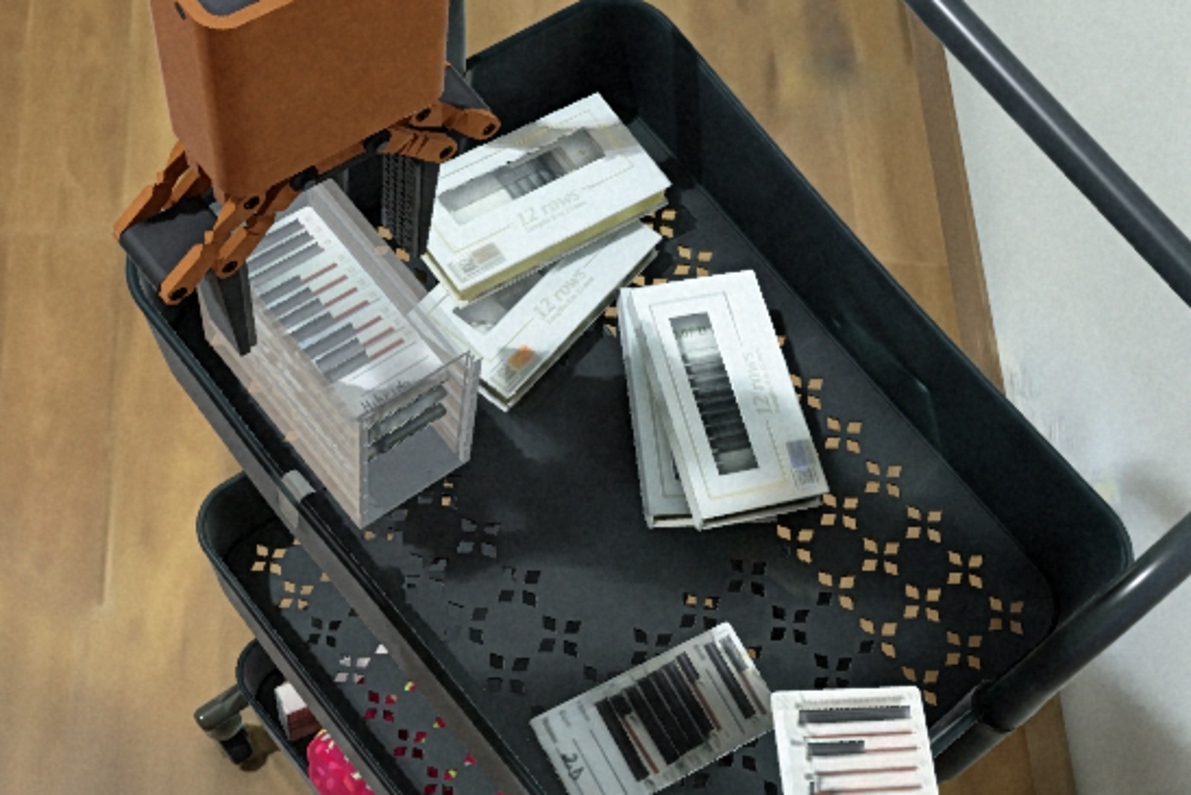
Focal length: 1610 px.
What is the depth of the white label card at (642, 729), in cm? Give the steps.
Actual size ≈ 9.8 cm
Endpoints: (557, 775), (756, 668)
Size in pixels = √((756 - 557)² + (775 - 668)²) = 226 px
Distance = focal length · actual size / size in pixels = 1610 · 9.8 / 226 = 69.8 cm
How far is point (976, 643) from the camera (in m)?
1.475
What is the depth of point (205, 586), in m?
1.329
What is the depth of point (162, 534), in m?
1.339
